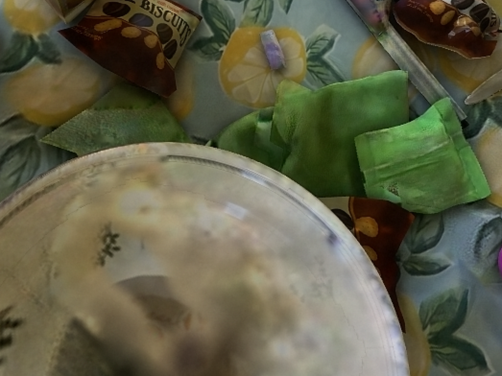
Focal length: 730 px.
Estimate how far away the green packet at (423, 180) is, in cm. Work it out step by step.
Real span ≈ 7.6 cm
Edges: (399, 125), (437, 212)
Span in the image = sqrt((437 - 399)^2 + (212 - 125)^2) = 95 px
Distance from the camera = focal length * real span / span in the image = 730 * 7.6 / 95 = 58.4 cm
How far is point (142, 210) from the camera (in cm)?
55.9
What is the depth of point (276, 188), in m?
0.53
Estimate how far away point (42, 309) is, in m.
0.55
